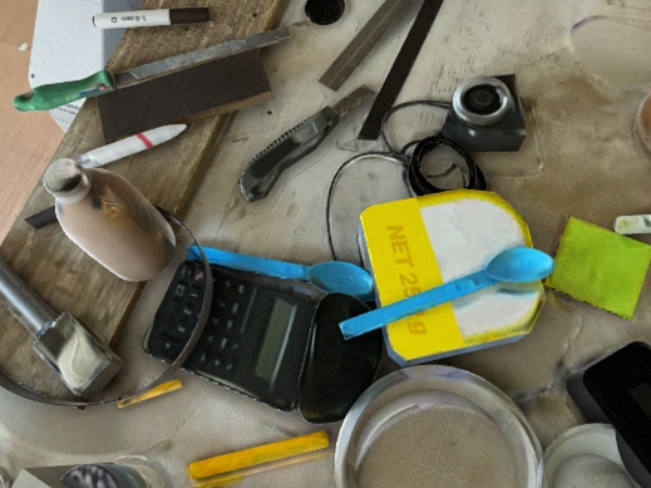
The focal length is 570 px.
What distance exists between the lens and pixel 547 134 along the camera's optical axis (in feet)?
1.926

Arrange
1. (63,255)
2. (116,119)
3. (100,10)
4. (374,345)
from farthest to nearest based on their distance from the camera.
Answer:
(100,10) > (116,119) > (63,255) > (374,345)

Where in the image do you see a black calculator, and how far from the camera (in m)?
(241, 356), 0.497 m

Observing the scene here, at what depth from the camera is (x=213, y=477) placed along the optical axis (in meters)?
0.478

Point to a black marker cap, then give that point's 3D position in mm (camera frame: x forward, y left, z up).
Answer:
(202, 15), at (622, 138, 255)

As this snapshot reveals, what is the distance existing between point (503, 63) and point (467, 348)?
0.319 m

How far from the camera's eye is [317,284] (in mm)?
522

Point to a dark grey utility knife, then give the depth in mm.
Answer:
(270, 164), 569 mm

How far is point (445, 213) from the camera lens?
51.7cm

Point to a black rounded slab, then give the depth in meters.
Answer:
[637, 404], 0.451 meters

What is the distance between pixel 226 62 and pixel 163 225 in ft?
0.663

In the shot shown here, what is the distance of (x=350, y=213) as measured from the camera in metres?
0.562

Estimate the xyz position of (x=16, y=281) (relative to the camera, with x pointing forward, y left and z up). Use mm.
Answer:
(511, 291, -36)

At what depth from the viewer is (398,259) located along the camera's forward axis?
503 mm

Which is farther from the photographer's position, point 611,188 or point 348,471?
point 611,188

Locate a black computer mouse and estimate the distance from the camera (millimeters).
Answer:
(334, 356), 482 millimeters

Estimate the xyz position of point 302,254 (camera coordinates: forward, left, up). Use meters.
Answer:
(0.549, 0.023, -0.010)

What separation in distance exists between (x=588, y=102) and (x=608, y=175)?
0.084m

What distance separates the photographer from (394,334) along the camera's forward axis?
1.573 feet

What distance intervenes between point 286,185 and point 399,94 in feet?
0.518

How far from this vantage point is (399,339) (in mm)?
478

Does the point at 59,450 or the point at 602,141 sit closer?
the point at 59,450
